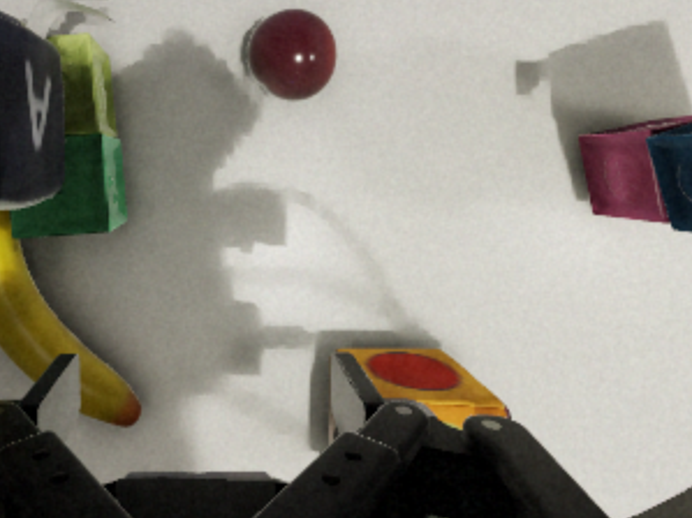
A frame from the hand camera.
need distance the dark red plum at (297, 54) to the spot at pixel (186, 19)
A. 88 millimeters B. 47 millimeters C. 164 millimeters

A. 88 millimeters

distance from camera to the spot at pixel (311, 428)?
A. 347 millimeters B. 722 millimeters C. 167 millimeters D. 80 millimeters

A. 347 millimeters

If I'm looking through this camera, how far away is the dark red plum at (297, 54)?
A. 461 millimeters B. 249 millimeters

B. 249 millimeters

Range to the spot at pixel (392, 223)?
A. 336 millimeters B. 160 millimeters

A. 336 millimeters

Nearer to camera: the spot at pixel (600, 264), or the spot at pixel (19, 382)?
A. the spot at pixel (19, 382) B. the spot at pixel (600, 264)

A. the spot at pixel (19, 382)

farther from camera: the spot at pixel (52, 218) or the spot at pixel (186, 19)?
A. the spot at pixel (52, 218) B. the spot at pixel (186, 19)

B. the spot at pixel (186, 19)

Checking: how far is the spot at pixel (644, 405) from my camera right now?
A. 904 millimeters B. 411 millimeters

B. 411 millimeters

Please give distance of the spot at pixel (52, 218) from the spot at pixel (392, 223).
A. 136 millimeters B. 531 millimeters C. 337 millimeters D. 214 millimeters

D. 214 millimeters

